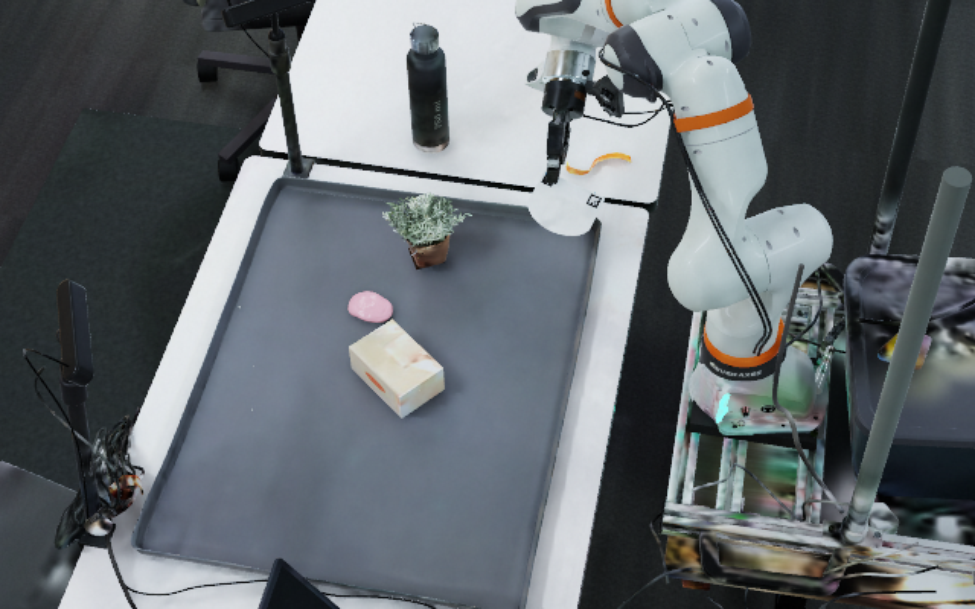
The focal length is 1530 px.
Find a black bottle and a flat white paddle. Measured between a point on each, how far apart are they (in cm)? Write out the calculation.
Black bottle: pixel (436, 124), depth ≈ 282.1 cm
Flat white paddle: pixel (559, 218), depth ≈ 262.1 cm
Gap in the image plane ≈ 28.6 cm
Depth gap = 282.1 - 262.1 = 20.0 cm
Distance = √(gap in the image plane² + depth gap²) = √(28.6² + 20.0²) = 34.9 cm
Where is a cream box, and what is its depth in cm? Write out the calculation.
Location: (380, 357)
Opposite edges: (365, 336), (429, 400)
Apparent size = √((429 - 365)² + (400 - 336)²) = 91 px
Actual size ≈ 14.9 cm
Distance = focal length × actual size / apparent size = 1530 × 14.9 / 91 = 250.5 cm
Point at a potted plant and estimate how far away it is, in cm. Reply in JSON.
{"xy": [428, 224], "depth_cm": 260.9}
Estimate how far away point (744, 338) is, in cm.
231.2
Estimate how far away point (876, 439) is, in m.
2.121
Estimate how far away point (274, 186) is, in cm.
280.2
